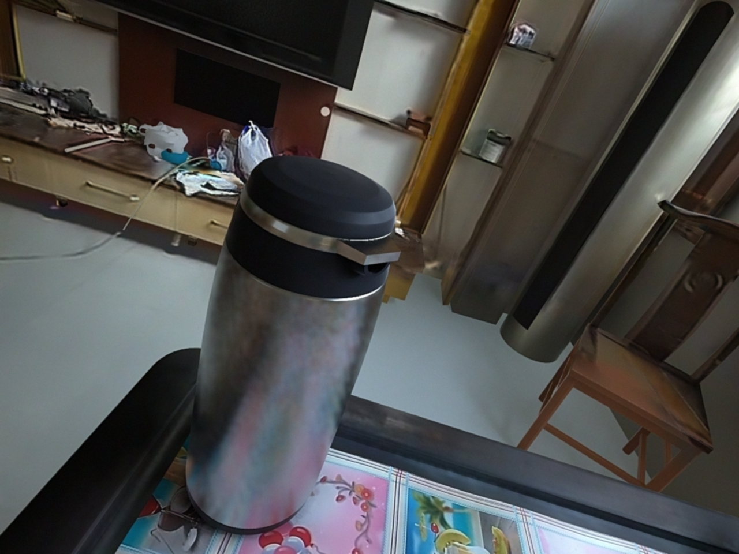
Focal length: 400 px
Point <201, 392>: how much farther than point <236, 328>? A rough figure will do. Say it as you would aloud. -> Five centimetres
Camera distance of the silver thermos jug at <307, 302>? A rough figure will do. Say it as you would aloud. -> Twenty-three centimetres
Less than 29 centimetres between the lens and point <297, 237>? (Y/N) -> Y
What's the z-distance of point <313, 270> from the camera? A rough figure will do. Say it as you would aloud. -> Twenty-two centimetres
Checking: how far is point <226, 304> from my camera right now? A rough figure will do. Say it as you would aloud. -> Twenty-five centimetres
